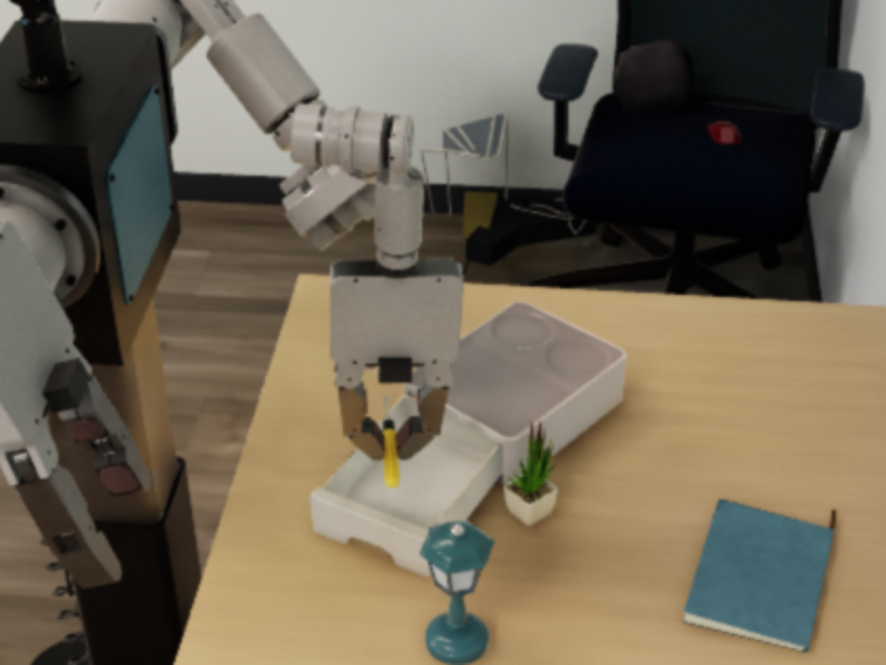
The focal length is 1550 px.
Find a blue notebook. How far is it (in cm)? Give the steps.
Location: (776, 597)
Opposite edges: (702, 555), (823, 582)
Apparent size = sqrt((823 - 702)**2 + (582 - 555)**2) = 124 px
Actual size ~ 15.0 cm
Distance from the camera = focal length * actual size / apparent size = 1550 * 15.0 / 124 = 187.5 cm
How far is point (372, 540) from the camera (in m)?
1.978
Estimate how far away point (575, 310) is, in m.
2.409
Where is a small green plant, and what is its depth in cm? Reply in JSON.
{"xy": [535, 498], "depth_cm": 201.0}
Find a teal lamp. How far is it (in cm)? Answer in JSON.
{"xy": [446, 636], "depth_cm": 185.1}
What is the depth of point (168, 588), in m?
2.076
